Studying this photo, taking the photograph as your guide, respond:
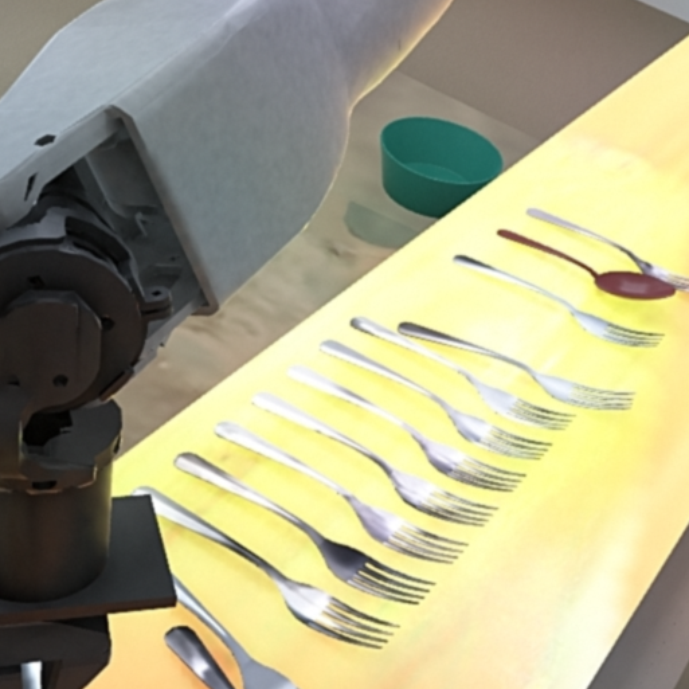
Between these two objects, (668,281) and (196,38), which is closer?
(196,38)

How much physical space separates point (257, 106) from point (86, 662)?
226mm

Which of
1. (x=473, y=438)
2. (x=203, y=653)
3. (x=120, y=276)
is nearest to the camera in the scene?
(x=120, y=276)

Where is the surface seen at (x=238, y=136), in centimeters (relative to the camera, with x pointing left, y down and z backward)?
(3.9, -7.6, -44.3)

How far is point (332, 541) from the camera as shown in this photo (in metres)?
0.71

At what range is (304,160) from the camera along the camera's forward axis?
0.48 metres

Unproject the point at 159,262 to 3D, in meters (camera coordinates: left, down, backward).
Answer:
(0.074, -0.032, -0.483)

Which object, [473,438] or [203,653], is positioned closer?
[203,653]

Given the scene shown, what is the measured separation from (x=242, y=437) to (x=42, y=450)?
1.075 ft

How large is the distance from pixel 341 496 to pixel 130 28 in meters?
0.36

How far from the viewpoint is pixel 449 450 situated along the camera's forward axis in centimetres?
79.2

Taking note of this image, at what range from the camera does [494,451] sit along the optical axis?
0.80m

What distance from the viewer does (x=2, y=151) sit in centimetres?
40.2

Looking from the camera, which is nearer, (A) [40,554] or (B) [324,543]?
(A) [40,554]

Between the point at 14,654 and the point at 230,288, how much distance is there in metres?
0.16

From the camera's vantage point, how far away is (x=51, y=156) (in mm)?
396

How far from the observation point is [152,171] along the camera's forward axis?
41.9cm

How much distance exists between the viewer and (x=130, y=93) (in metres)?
0.41

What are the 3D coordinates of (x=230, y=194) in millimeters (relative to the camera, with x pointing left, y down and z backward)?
(42, -55, -445)

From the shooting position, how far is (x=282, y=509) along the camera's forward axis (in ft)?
2.33

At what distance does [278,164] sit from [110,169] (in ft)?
0.21

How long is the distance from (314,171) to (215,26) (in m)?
0.07

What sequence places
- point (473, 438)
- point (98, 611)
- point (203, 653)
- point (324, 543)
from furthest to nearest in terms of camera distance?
point (473, 438)
point (324, 543)
point (203, 653)
point (98, 611)
